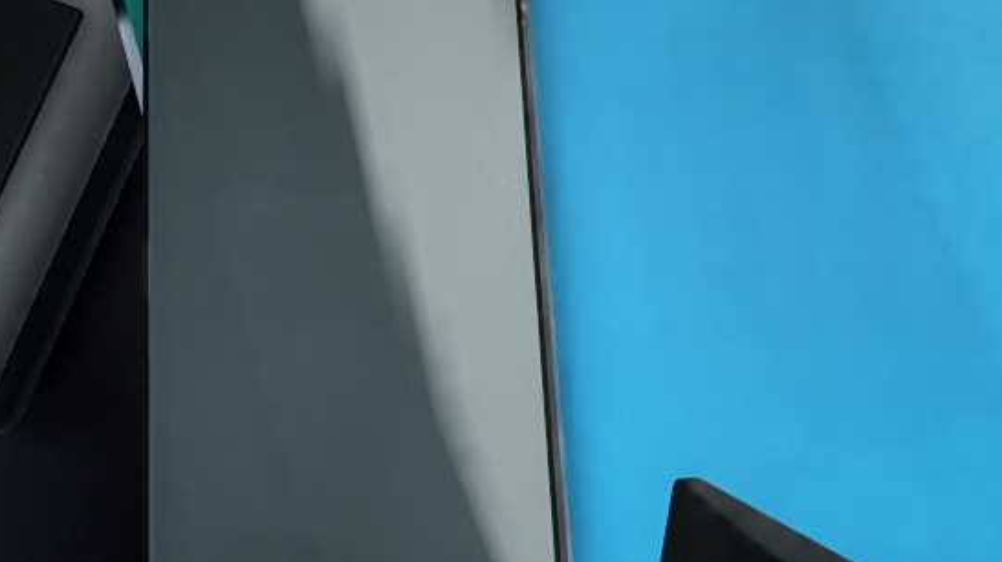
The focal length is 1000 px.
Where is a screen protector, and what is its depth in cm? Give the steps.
Position in the image: (281, 350)
Opposite edges: (142, 235), (538, 235)
Span in the image = 538 - 142 = 396 px
Actual span ≈ 7.1 cm
Depth = focal length × actual span / span in the image = 1000 × 7.1 / 396 = 17.9 cm
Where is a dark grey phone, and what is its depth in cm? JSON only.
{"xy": [539, 176], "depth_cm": 18.8}
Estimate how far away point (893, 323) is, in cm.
19.6
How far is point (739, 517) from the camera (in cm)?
9.8
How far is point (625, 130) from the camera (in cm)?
19.9
